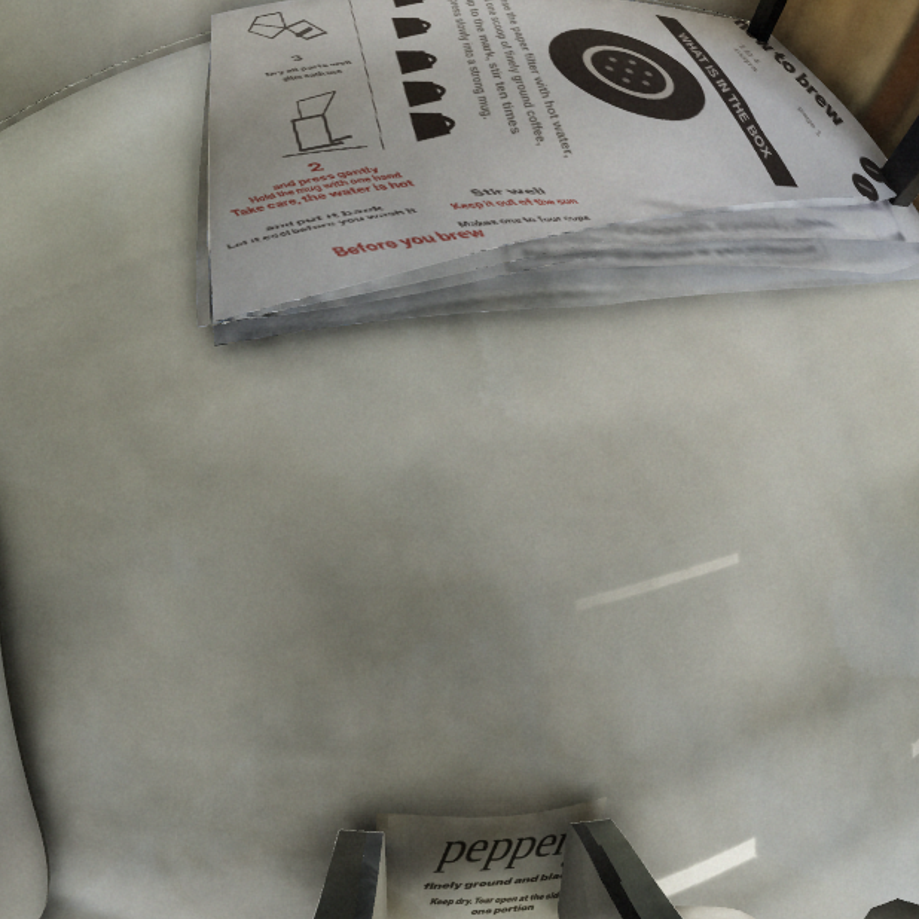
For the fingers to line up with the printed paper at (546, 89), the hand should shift two centimetres right.
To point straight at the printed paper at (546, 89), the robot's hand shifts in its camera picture up.
